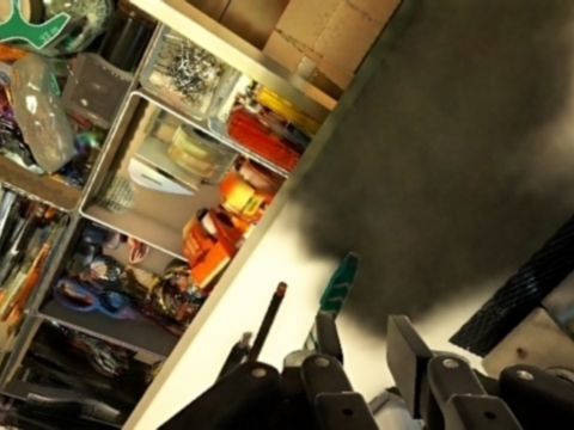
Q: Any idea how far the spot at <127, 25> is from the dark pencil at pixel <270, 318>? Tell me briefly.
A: The distance is about 28.6 centimeters.
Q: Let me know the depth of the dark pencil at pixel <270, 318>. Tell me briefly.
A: The depth is 32.2 centimeters.
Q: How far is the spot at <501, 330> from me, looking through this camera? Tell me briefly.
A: 36.3 centimeters or so.
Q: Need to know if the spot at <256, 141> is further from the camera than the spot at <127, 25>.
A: yep
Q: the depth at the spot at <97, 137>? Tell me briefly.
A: Around 44.0 centimeters.
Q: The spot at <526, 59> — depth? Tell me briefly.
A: Approximately 25.7 centimeters.
